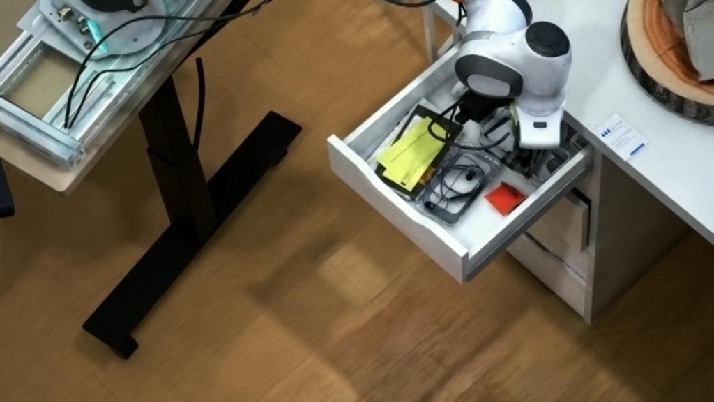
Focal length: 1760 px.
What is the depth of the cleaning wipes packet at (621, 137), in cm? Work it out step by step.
True span ~ 7.4 cm
Edges: (604, 122), (636, 151)
Span in the image = sqrt((636 - 604)**2 + (151 - 122)**2) = 43 px
Depth = focal length * true span / span in the image = 1760 * 7.4 / 43 = 302.9 cm
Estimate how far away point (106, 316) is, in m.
3.527
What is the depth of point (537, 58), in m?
2.698
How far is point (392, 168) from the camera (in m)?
3.039
